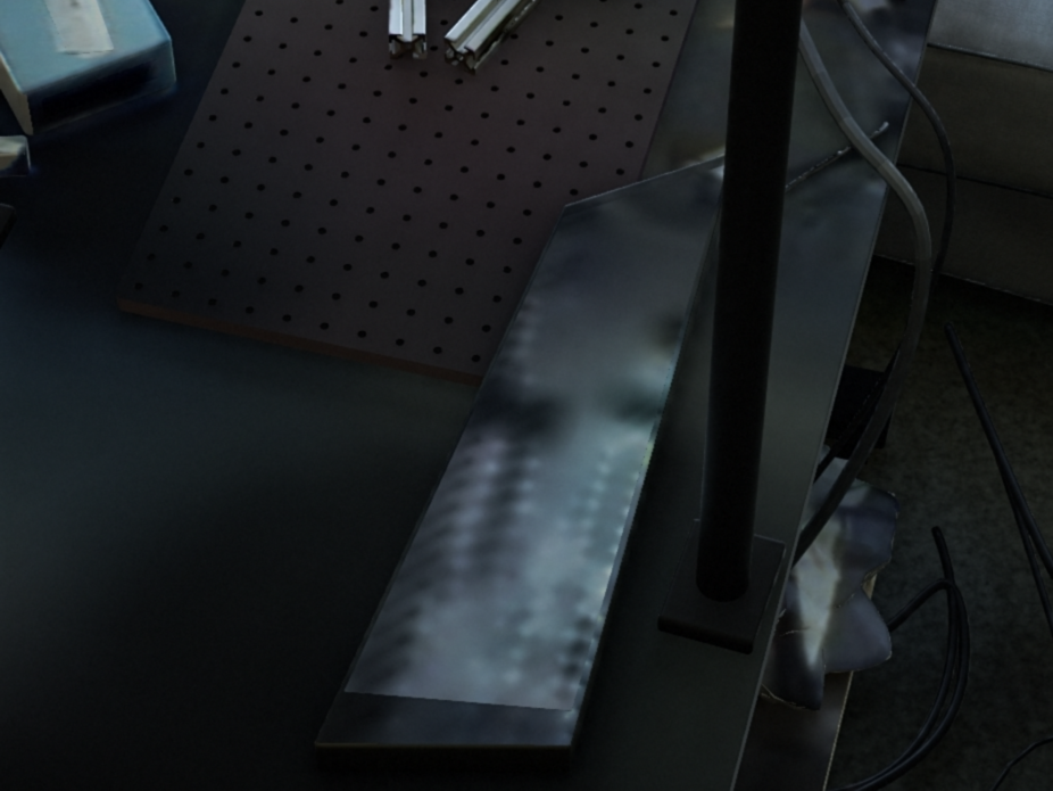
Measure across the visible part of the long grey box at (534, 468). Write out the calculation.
True span ≈ 12.8 cm
Edges: (458, 433), (640, 518)
Span in the image = √((640 − 458)² + (518 − 433)²) = 201 px
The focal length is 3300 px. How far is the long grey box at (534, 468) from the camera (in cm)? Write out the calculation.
Distance from the camera = focal length × true span ÷ span in the image = 3300 × 12.8 ÷ 201 = 210.1 cm
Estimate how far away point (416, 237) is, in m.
2.18
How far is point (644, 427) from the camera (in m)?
2.06
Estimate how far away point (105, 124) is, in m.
2.25
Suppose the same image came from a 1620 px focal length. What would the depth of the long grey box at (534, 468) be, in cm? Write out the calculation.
Distance from the camera = focal length × true span ÷ span in the image = 1620 × 12.8 ÷ 201 = 103.2 cm
